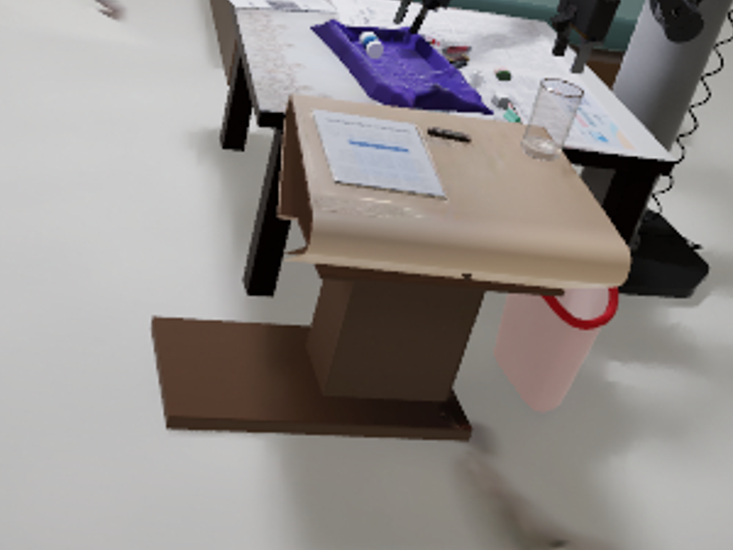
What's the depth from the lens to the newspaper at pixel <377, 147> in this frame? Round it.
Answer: Looking through the camera, the newspaper at pixel <377, 147> is about 202 cm away.
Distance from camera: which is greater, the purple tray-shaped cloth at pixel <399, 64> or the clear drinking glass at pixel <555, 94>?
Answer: In terms of distance to the camera, between the purple tray-shaped cloth at pixel <399, 64> and the clear drinking glass at pixel <555, 94> the larger belongs to the purple tray-shaped cloth.
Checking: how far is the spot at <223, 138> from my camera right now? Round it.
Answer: The estimated depth of the spot at <223, 138> from the camera is 302 cm.
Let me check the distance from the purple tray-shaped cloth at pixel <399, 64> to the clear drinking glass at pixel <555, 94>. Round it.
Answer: The straight-line distance between the purple tray-shaped cloth at pixel <399, 64> and the clear drinking glass at pixel <555, 94> is 55 cm.
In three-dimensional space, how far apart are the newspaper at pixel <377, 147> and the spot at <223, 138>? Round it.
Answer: The distance from the newspaper at pixel <377, 147> to the spot at <223, 138> is 108 cm.
